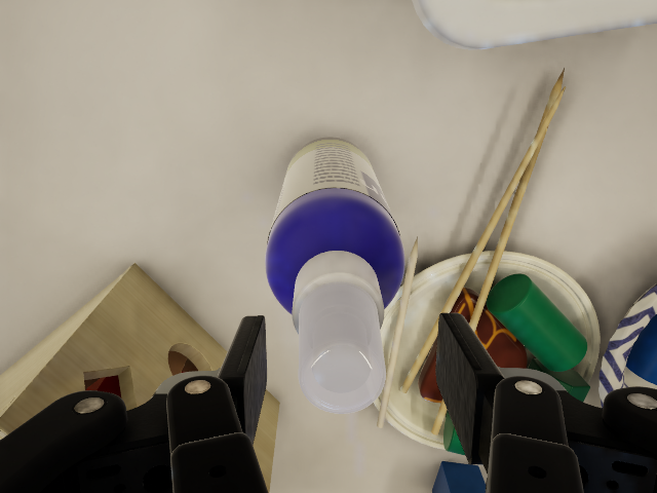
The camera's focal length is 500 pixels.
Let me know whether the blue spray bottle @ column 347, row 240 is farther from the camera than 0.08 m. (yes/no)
yes
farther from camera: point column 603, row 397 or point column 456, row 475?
point column 456, row 475
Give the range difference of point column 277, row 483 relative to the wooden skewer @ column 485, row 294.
roughly 0.078 m
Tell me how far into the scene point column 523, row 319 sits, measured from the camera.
roughly 0.275 m
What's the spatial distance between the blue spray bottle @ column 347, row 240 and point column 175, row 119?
roughly 0.160 m
